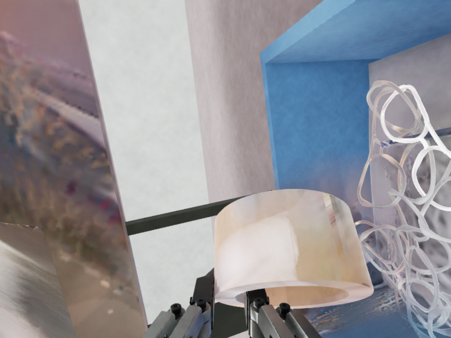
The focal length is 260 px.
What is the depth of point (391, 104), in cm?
32.9
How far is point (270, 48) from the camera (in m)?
0.33
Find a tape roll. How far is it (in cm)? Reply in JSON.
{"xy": [325, 255], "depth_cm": 13.8}
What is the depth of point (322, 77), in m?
0.37
